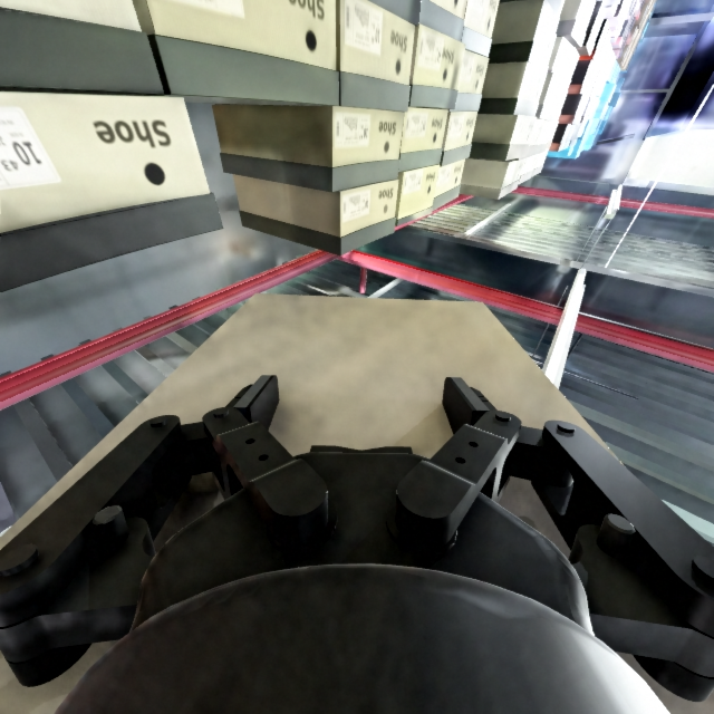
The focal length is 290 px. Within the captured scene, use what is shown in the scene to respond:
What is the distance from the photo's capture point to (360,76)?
0.453m

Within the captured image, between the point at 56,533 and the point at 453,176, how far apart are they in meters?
1.140

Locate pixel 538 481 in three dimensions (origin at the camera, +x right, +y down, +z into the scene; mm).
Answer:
(62, 43, 99)

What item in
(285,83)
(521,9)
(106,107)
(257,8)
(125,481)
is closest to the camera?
(125,481)

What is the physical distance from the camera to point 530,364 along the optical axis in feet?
0.603

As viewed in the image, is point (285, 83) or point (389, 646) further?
point (285, 83)

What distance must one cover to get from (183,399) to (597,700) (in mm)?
170

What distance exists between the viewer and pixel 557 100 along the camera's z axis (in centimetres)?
127.0

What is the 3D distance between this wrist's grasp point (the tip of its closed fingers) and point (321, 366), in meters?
0.036

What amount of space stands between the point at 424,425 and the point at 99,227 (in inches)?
12.72

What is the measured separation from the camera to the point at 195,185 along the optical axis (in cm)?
30.3

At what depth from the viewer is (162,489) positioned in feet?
0.312

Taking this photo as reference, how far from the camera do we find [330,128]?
0.471 m

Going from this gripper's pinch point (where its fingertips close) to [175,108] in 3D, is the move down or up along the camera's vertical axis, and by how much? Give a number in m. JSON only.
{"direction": "up", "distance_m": 0.246}

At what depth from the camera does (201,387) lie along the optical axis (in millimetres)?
160

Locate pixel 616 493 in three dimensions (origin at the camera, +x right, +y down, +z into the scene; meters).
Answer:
(0.062, 0.033, 0.069)

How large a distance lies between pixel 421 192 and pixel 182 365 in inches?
31.79

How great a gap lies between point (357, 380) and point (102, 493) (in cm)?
11.7

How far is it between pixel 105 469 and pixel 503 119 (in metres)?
1.238

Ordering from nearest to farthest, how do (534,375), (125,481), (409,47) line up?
1. (125,481)
2. (534,375)
3. (409,47)

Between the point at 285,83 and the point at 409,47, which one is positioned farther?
the point at 409,47

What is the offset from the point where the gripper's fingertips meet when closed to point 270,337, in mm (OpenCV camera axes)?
(-65, -31, 56)

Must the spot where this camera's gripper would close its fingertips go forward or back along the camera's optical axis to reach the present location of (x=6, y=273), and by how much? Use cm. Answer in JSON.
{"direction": "forward", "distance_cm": 6.7}

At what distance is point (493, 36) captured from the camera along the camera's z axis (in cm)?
81.6

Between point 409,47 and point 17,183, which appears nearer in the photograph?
point 17,183

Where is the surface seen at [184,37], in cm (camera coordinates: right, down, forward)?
(-16.2, -30.1, 27.1)

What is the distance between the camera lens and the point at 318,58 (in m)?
0.385
